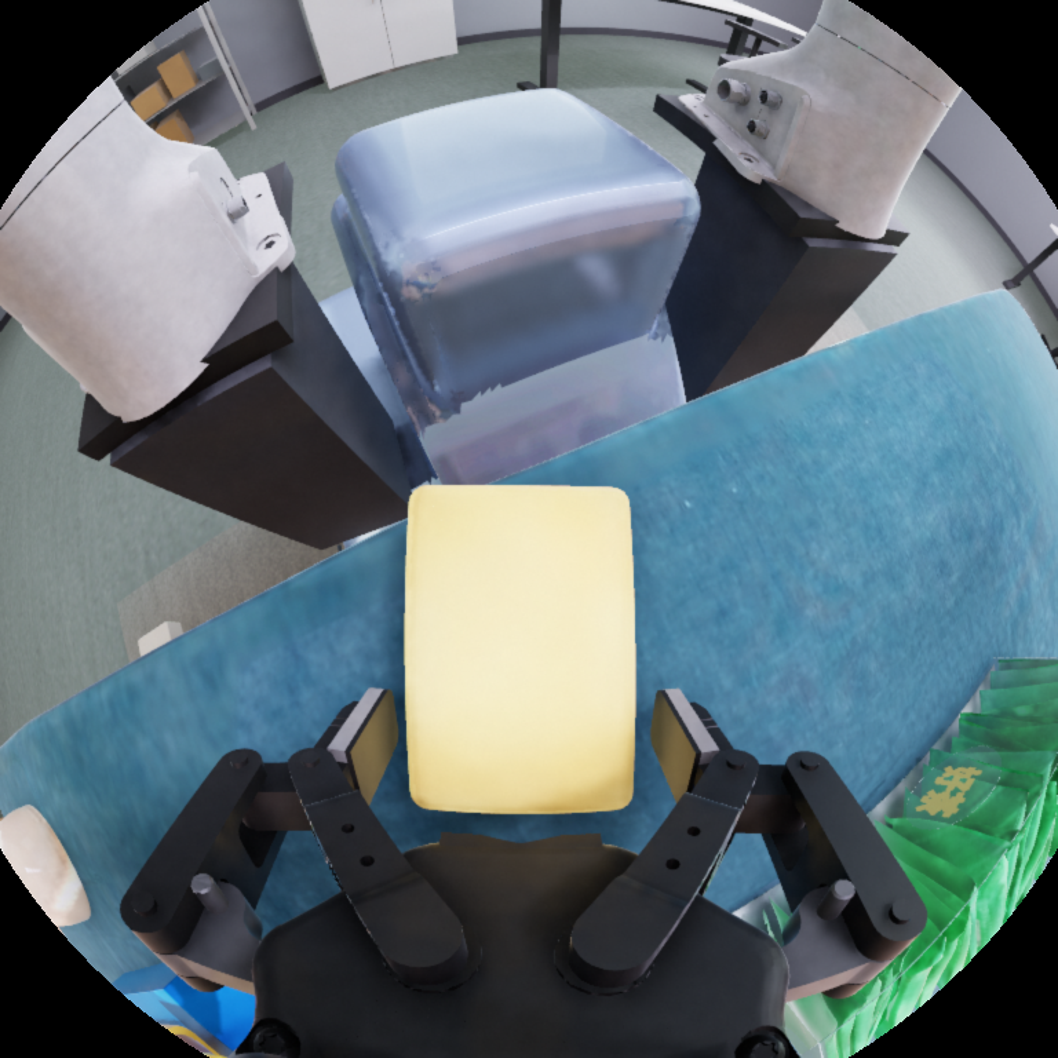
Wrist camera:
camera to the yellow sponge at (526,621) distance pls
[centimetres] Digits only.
12.7
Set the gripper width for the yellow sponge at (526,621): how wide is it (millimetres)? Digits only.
71
